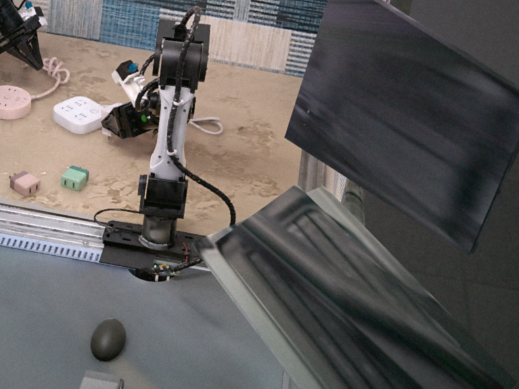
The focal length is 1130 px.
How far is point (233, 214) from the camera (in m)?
2.037
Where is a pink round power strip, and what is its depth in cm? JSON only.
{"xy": [2, 102], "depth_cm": 240.6}
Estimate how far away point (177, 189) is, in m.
2.014
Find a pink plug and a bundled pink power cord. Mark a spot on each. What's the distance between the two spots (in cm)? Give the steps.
Pink plug: pixel (23, 182), depth ≈ 217.6 cm
Bundled pink power cord: pixel (56, 72), depth ≈ 254.7 cm
Difference across the image ≈ 23.4 cm
Depth difference = 254.7 - 217.6 = 37.1 cm
Total distance = √(difference across the image² + depth difference²) = √(23.4² + 37.1²) = 43.9 cm
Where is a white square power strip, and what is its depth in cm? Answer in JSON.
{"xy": [76, 118], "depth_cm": 238.6}
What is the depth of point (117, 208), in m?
2.184
